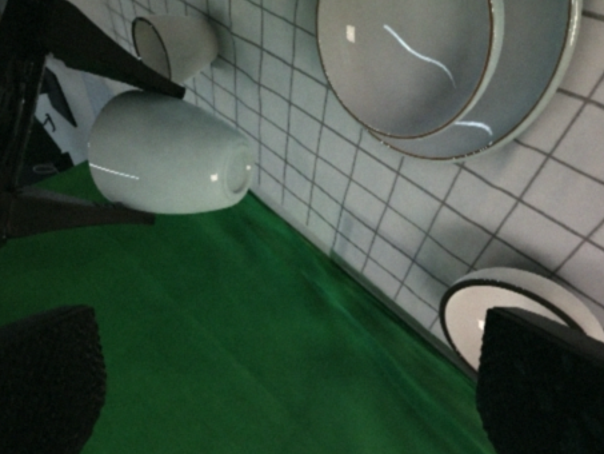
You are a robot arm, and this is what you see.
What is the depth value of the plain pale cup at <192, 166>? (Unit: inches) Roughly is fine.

8 in.

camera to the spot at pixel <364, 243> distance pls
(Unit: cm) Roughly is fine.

43 cm.

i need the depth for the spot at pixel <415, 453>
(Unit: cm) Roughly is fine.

37 cm.

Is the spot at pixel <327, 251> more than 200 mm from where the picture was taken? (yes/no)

Yes.

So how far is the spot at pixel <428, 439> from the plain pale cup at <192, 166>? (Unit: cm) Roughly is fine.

36 cm.

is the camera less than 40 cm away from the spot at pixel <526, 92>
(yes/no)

Yes.

